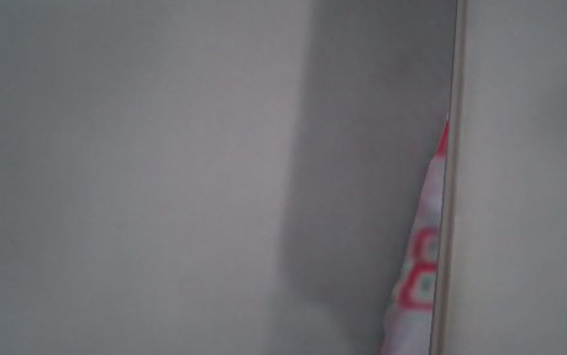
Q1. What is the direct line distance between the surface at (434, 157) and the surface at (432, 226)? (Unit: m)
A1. 0.043

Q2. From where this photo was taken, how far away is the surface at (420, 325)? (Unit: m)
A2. 0.382

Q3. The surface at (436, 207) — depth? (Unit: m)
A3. 0.408

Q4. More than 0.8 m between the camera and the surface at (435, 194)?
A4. No

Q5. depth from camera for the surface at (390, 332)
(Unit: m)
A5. 0.382

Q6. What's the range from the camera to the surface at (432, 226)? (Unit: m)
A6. 0.403

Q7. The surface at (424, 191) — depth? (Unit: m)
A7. 0.413

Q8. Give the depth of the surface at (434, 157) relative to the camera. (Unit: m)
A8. 0.421

